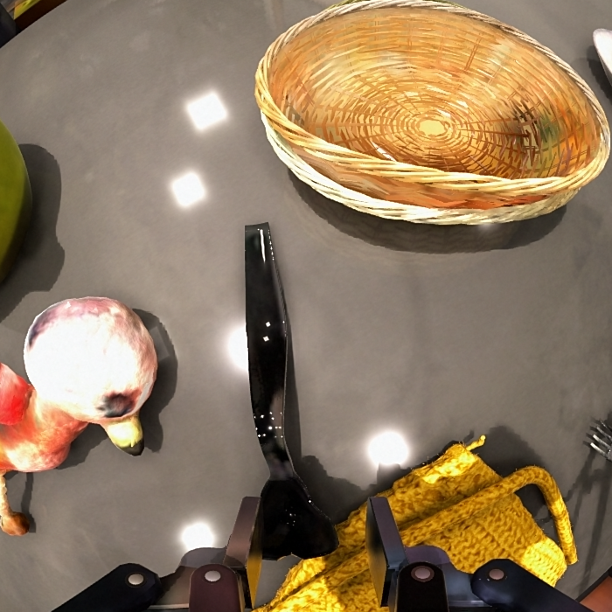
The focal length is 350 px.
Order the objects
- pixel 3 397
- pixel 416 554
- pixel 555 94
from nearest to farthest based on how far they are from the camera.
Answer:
pixel 416 554 < pixel 3 397 < pixel 555 94

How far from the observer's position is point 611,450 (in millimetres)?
186

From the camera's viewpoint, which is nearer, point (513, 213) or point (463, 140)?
point (513, 213)

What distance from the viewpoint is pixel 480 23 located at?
0.187 meters

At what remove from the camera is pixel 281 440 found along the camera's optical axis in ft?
0.540

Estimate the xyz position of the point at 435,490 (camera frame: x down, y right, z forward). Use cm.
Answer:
(10.4, 7.3, 16.9)

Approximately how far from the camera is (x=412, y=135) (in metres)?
0.216

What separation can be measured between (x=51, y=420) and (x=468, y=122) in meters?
0.342

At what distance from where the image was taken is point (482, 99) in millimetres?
225

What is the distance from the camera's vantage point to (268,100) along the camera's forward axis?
0.511ft

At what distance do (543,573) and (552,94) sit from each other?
0.355 meters

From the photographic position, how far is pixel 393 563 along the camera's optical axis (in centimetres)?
7.3

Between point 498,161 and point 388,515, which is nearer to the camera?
point 388,515

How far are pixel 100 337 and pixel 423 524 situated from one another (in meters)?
0.195

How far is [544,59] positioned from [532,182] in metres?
0.159

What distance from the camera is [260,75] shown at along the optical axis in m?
0.158

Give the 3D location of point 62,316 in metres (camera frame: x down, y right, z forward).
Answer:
(0.006, -0.123, 0.147)
